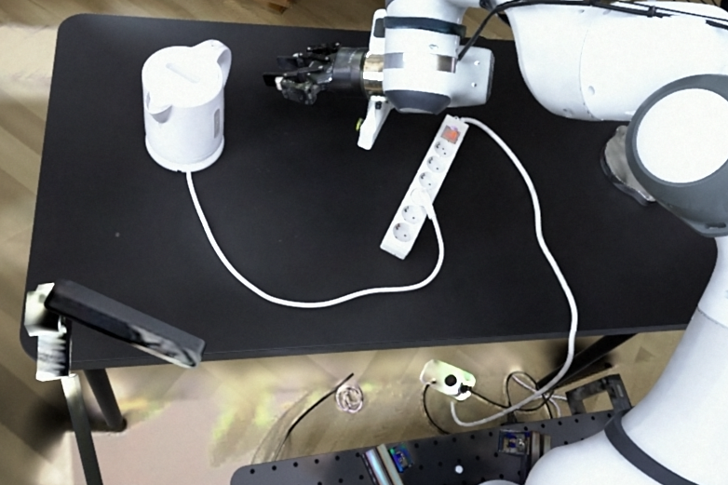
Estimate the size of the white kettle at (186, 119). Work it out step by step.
True size: about 19.5 cm
Endpoints: (186, 46), (186, 164)
Apparent size = 164 - 46 = 118 px
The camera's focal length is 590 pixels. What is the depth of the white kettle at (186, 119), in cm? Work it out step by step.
Distance from the camera = focal length * true size / apparent size = 590 * 19.5 / 118 = 97.5 cm
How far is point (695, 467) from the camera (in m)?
0.444
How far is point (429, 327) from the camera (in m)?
1.011
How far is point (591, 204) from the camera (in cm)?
120.5
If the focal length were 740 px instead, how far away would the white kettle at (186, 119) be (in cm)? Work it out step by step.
Distance from the camera = focal length * true size / apparent size = 740 * 19.5 / 118 = 122.3 cm
